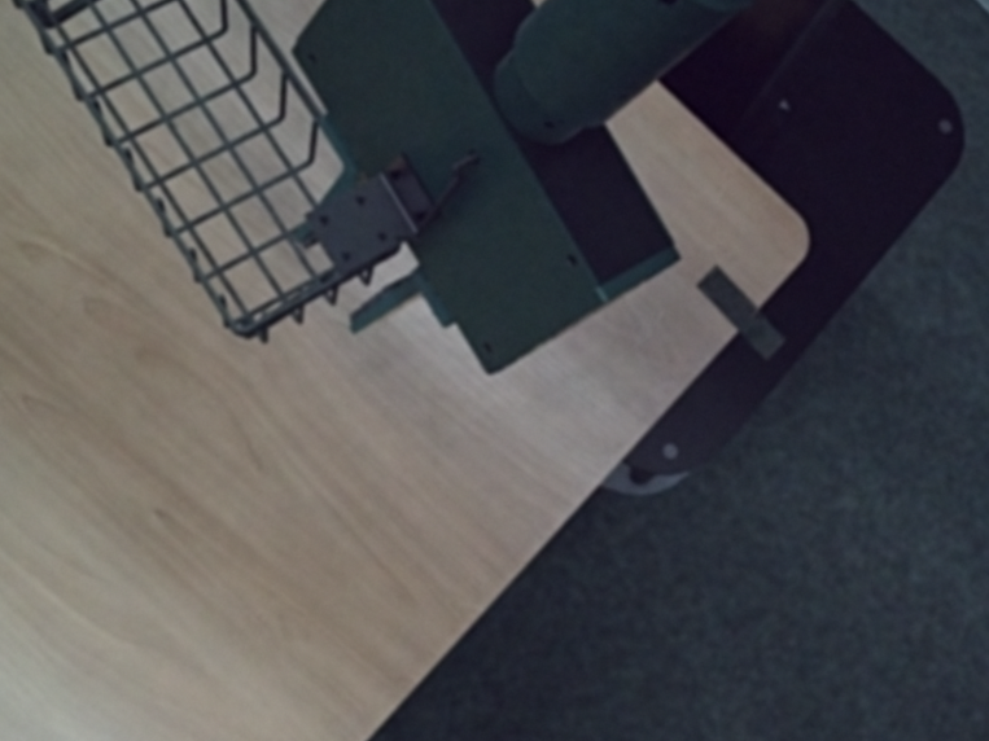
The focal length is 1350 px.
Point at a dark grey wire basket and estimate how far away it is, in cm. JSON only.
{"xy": [43, 22], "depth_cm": 68.7}
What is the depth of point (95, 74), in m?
0.809
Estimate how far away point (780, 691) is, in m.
1.495
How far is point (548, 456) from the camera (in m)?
0.831
